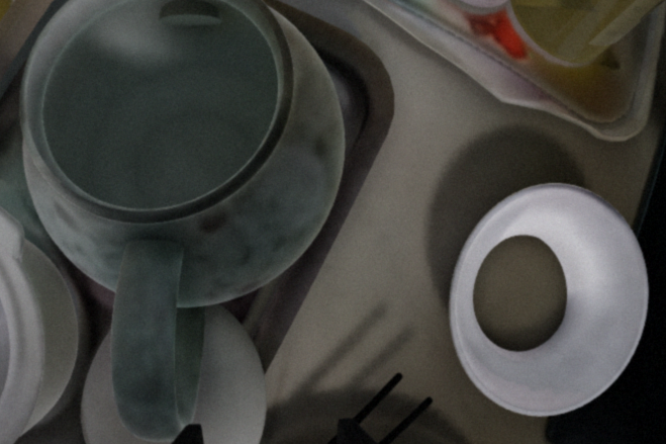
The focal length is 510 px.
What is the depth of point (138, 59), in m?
0.24
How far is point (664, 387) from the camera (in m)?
0.25
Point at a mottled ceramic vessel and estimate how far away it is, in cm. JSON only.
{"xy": [155, 159], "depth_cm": 25.7}
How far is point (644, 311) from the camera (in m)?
0.21
